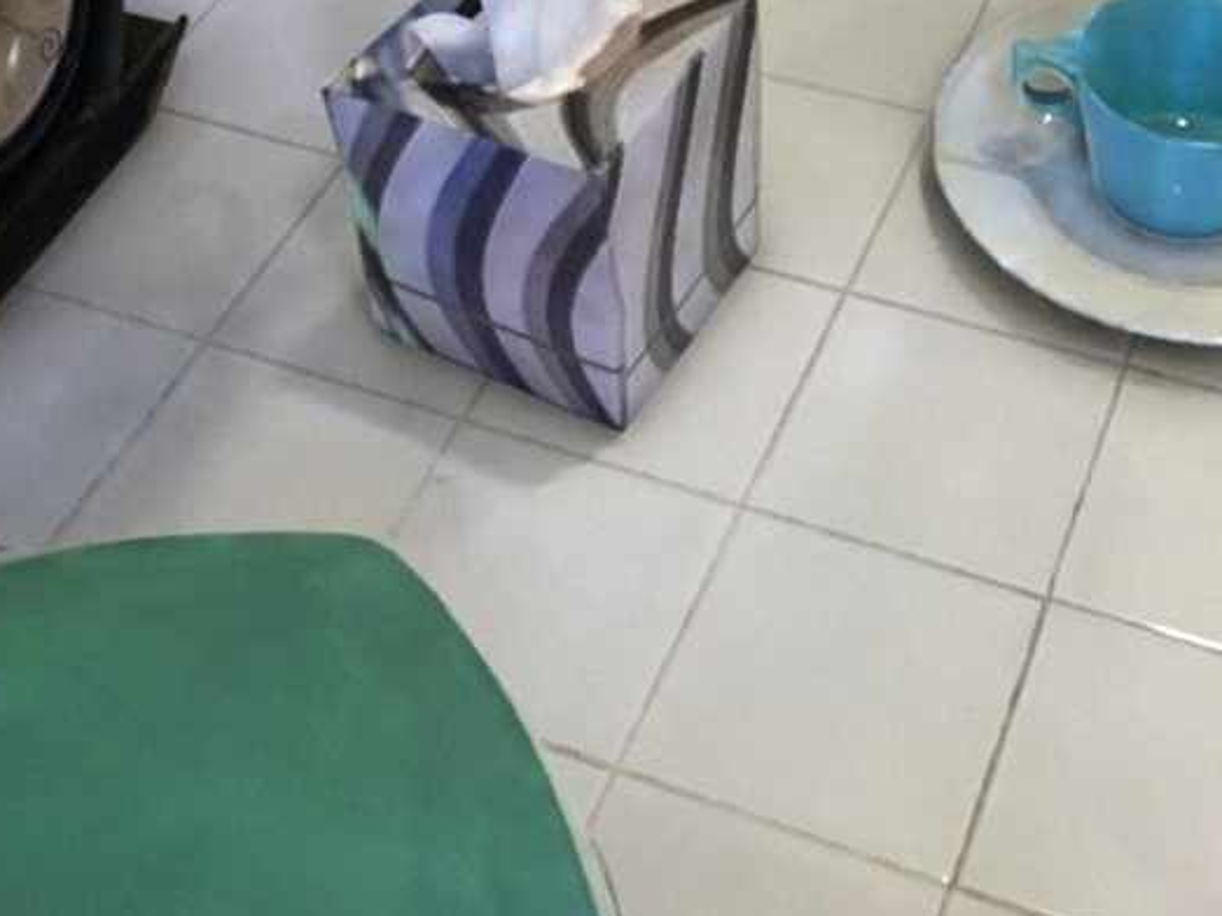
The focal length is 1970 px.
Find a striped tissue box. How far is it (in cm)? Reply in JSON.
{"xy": [653, 204], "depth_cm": 67.8}
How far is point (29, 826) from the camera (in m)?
0.36
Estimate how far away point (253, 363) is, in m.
0.76
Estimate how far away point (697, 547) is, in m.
0.69
